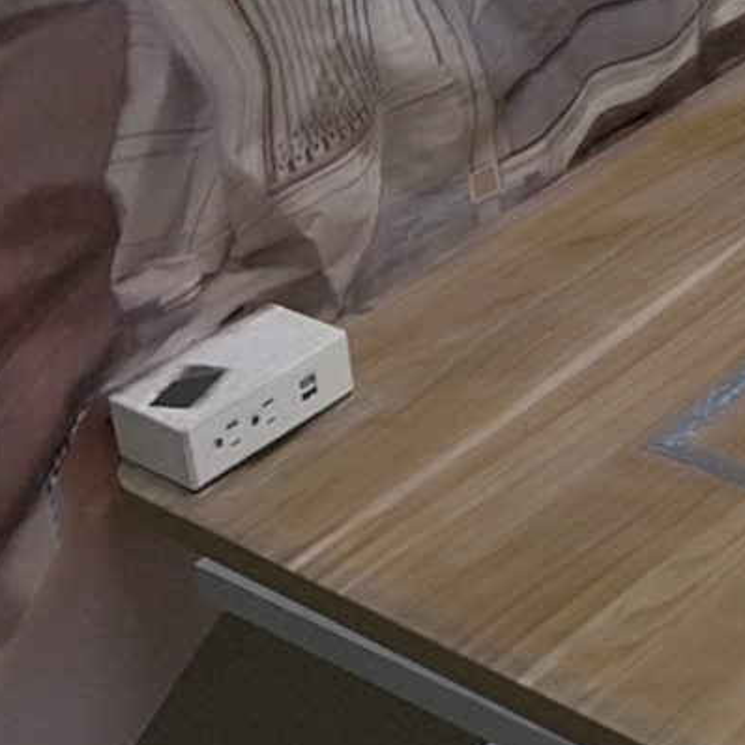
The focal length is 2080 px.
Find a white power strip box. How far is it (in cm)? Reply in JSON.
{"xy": [212, 433], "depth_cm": 124.1}
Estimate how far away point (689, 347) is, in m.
1.352
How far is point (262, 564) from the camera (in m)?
1.196
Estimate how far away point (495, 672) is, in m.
1.093
